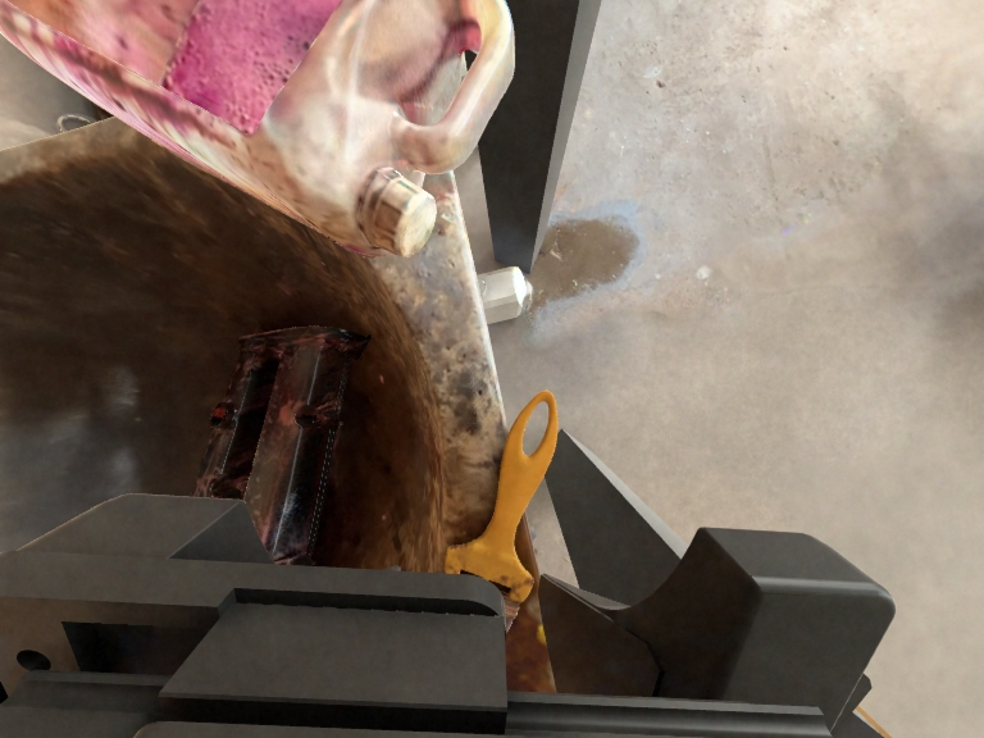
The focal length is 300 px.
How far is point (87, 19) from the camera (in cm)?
21.0
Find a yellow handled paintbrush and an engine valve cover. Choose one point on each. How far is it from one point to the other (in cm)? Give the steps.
Yellow handled paintbrush: pixel (490, 559), depth ≈ 25.0 cm
Engine valve cover: pixel (300, 410), depth ≈ 38.7 cm
Gap in the image plane ≈ 26.4 cm
Depth gap = 38.7 − 25.0 = 13.7 cm
Total distance = √(gap in the image plane² + depth gap²) = √(26.4² + 13.7²) = 29.7 cm
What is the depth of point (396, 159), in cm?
19.1
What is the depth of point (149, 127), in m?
0.178
